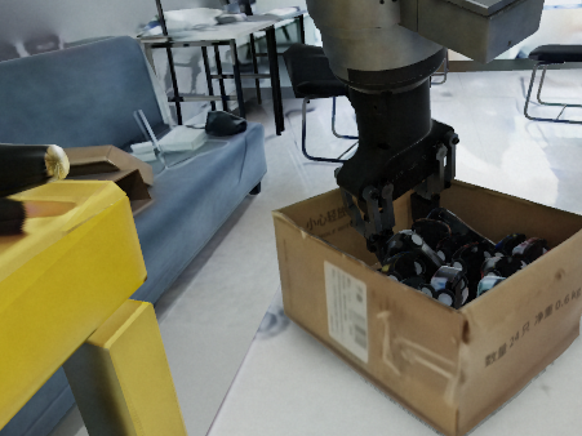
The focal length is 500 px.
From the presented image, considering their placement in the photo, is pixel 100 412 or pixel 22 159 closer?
pixel 22 159

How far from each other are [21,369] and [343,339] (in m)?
0.20

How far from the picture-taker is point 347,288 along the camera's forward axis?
1.000 feet

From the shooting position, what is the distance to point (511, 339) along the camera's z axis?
26.6cm

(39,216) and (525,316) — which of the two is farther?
(525,316)

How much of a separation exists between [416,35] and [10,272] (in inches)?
8.17

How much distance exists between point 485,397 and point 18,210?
0.25m

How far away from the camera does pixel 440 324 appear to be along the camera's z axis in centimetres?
24.7

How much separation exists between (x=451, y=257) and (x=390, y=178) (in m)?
0.07

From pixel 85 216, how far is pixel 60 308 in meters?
0.04

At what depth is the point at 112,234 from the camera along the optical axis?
21.9 centimetres

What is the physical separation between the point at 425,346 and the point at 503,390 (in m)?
0.07

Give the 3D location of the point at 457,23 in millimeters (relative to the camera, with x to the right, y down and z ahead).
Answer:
(73, -85, 213)

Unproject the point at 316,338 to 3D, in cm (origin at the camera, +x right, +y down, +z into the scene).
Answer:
(1.9, 8.7, 36.0)

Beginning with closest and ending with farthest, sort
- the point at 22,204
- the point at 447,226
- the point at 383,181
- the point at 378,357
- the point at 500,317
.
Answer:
the point at 22,204, the point at 500,317, the point at 378,357, the point at 383,181, the point at 447,226

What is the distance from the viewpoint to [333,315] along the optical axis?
12.98 inches

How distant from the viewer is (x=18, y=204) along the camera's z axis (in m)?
0.23

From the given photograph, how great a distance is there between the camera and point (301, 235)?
1.092 feet

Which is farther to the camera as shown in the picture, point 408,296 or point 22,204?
point 408,296

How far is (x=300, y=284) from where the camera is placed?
0.36m

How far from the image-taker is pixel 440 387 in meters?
0.26

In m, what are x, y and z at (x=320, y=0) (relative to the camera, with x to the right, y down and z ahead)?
(0.015, -0.109, 0.251)

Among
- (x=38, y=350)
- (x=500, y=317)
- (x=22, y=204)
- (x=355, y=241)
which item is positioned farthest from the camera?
(x=355, y=241)
